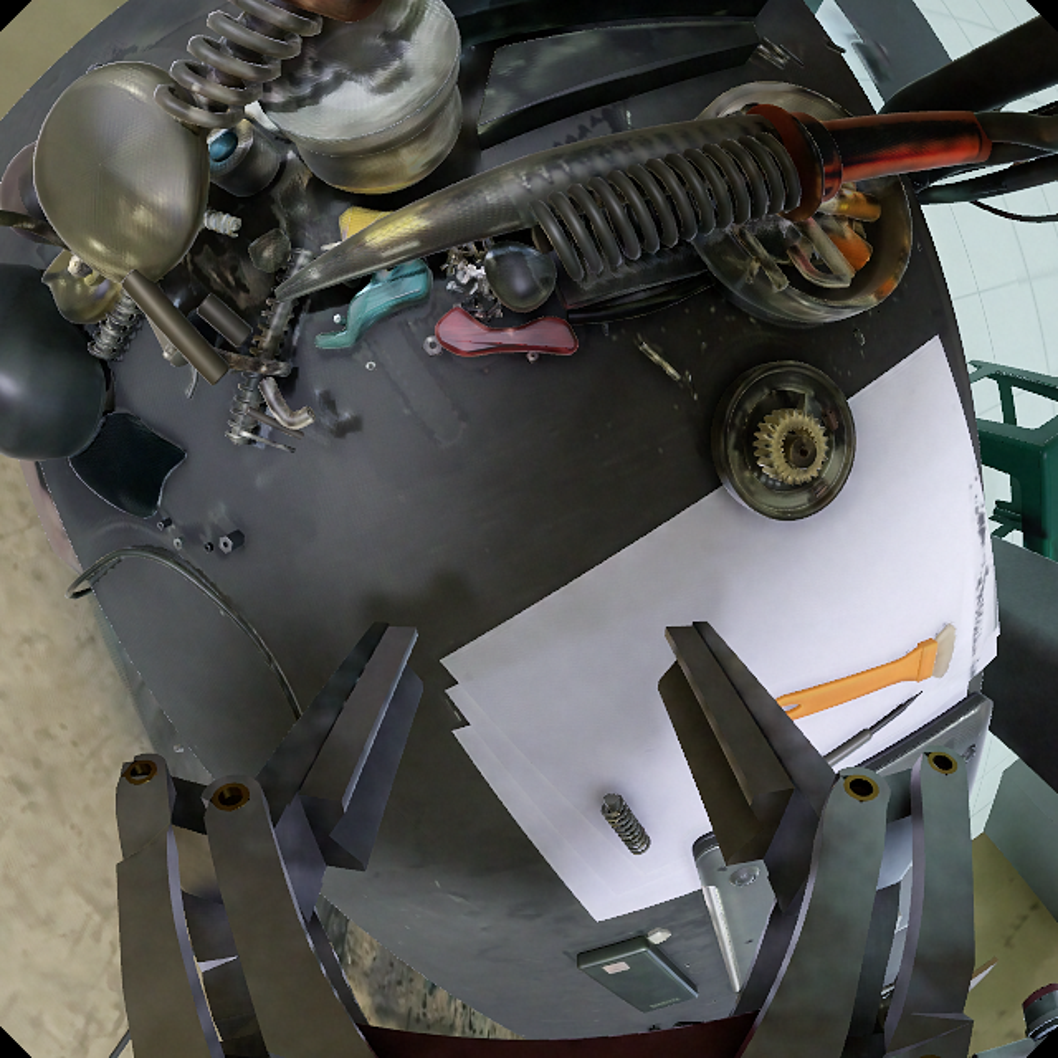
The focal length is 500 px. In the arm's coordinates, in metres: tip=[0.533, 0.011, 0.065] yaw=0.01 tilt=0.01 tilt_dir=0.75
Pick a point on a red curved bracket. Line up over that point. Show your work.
Red curved bracket: at (467, 343)
Where the gripper would land: (535, 553)
Gap right in the picture ≈ -0.026 m
Gap up in the picture ≈ 0.087 m
Picture right, in the arm's axes = (cos(yaw), sin(yaw)) = (cos(0.01), sin(0.01)) = (1.000, 0.010)
Picture up, in the arm's axes = (-sin(yaw), cos(yaw)) = (-0.010, 1.000)
Move = gap right * picture right + gap up * picture up = -0.026 * (1.000, 0.010) + 0.087 * (-0.010, 1.000) = (-0.027, 0.087) m
Goal = tip + move = (0.533, 0.011) + (-0.027, 0.087) = (0.506, 0.098) m
Length of the move = sqrt((-0.027)^2 + 0.087^2) = 0.091 m
Lined up already (within 0.02 m)? 0.091 >= 0.02, so no
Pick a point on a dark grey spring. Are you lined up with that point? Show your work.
Dark grey spring: at (619, 810)
Where the gripper would land: (535, 553)
Gap right in the picture ≈ 0.044 m
Gap up in the picture ≈ -0.135 m
Picture right, in the arm's axes = (cos(yaw), sin(yaw)) = (cos(0.01), sin(0.01)) = (1.000, 0.010)
Picture up, in the arm's axes = (-sin(yaw), cos(yaw)) = (-0.010, 1.000)
Move = gap right * picture right + gap up * picture up = 0.044 * (1.000, 0.010) + (-0.135) * (-0.010, 1.000) = (0.045, -0.135) m
Goal = tip + move = (0.533, 0.011) + (0.045, -0.135) = (0.578, -0.124) m
Length of the move = sqrt(0.045^2 + (-0.135)^2) = 0.142 m
Lined up (within 0.02 m)? 0.142 >= 0.02, so no
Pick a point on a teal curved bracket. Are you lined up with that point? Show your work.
Teal curved bracket: at (392, 298)
Where the gripper would land: (535, 553)
Gap right in the picture ≈ -0.053 m
Gap up in the picture ≈ 0.105 m
Picture right, in the arm's axes = (cos(yaw), sin(yaw)) = (cos(0.01), sin(0.01)) = (1.000, 0.010)
Picture up, in the arm's axes = (-sin(yaw), cos(yaw)) = (-0.010, 1.000)
Move = gap right * picture right + gap up * picture up = -0.053 * (1.000, 0.010) + 0.105 * (-0.010, 1.000) = (-0.054, 0.104) m
Goal = tip + move = (0.533, 0.011) + (-0.054, 0.104) = (0.479, 0.115) m
Length of the move = sqrt((-0.054)^2 + 0.104^2) = 0.117 m
Lined up (within 0.02 m)? 0.117 >= 0.02, so no
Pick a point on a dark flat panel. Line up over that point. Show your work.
Dark flat panel: at (519, 85)
Where the gripper would land: (535, 553)
Gap right in the picture ≈ -0.006 m
Gap up in the picture ≈ 0.194 m
Picture right, in the arm's axes = (cos(yaw), sin(yaw)) = (cos(0.01), sin(0.01)) = (1.000, 0.010)
Picture up, in the arm's axes = (-sin(yaw), cos(yaw)) = (-0.010, 1.000)
Move = gap right * picture right + gap up * picture up = -0.006 * (1.000, 0.010) + 0.194 * (-0.010, 1.000) = (-0.008, 0.194) m
Goal = tip + move = (0.533, 0.011) + (-0.008, 0.194) = (0.525, 0.205) m
Length of the move = sqrt((-0.008)^2 + 0.194^2) = 0.194 m
Lined up already (within 0.02 m)? 0.194 >= 0.02, so no
